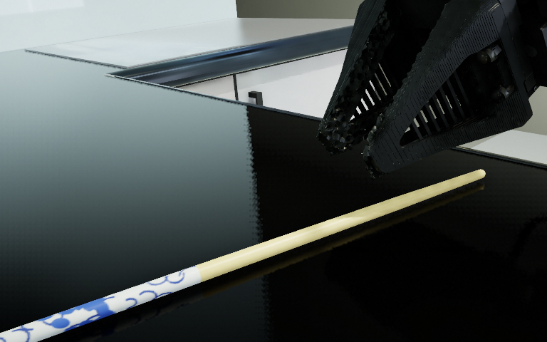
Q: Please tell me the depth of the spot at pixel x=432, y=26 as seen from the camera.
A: Approximately 25.4 centimetres
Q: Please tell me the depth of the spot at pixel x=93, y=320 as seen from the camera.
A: Approximately 19.2 centimetres
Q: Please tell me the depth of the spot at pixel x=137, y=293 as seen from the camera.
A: Approximately 19.7 centimetres
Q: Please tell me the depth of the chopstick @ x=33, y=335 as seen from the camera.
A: Approximately 18.1 centimetres
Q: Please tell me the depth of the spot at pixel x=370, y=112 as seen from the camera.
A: Approximately 27.0 centimetres
